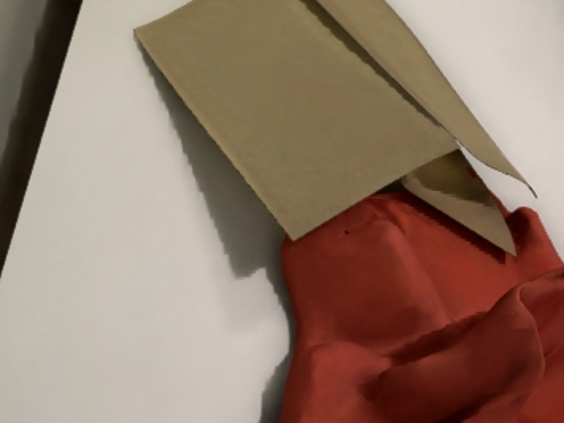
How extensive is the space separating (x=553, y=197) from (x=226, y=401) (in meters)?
0.214

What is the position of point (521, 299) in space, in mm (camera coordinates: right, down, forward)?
(98, 36, 366)

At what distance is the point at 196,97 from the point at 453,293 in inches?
6.54

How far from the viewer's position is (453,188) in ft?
1.536

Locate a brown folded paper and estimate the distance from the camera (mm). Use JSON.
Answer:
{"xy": [323, 94], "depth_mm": 458}

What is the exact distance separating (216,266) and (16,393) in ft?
0.377

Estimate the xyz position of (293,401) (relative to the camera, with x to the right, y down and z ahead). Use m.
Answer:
(0.005, 0.087, 0.402)

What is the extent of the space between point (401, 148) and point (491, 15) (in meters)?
0.150

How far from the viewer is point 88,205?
453 mm

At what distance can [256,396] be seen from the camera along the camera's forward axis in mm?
428

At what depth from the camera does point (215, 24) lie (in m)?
0.493

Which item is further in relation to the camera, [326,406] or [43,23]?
[43,23]

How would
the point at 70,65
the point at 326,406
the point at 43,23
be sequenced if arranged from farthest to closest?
the point at 43,23 > the point at 70,65 > the point at 326,406

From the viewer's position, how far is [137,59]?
0.490m

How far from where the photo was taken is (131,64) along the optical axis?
489 millimetres

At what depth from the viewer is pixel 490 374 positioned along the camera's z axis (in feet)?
1.153

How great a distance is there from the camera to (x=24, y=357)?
419 mm

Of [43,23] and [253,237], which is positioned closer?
[253,237]
